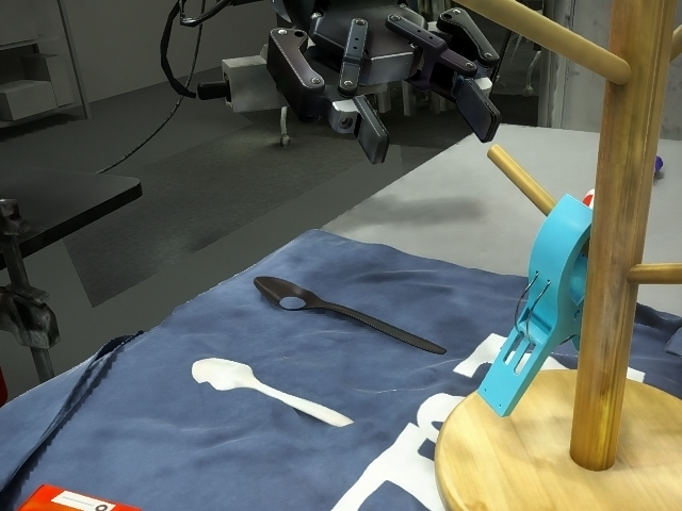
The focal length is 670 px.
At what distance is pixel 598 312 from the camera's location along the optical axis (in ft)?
1.02

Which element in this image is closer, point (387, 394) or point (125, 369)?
point (387, 394)

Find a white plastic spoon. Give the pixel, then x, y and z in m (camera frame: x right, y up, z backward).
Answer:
(225,375), at (-0.079, -0.082, -0.460)

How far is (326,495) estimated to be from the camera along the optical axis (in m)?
0.37

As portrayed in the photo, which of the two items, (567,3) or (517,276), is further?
(567,3)

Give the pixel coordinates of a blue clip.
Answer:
[557,314]

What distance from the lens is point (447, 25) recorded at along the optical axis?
445mm

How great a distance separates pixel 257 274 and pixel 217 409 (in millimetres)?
189

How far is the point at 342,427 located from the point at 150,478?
4.50 inches

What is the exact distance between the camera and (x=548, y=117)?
149.6cm

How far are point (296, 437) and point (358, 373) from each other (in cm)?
7.4

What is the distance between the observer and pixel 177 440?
1.351ft

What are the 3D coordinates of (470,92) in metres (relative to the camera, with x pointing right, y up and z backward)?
(0.079, 0.100, -0.410)

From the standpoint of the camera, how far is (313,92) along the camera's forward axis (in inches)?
15.08

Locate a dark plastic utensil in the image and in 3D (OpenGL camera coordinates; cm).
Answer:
[272, 287], at (-5.8, -2.8, -57.0)

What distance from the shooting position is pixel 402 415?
0.41 meters

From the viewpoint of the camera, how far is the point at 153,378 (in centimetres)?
47.0

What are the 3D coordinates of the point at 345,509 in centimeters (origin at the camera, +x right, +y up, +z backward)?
(0.3, -13.4, -35.4)

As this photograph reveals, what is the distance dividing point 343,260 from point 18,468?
319mm

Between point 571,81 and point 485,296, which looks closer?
point 485,296
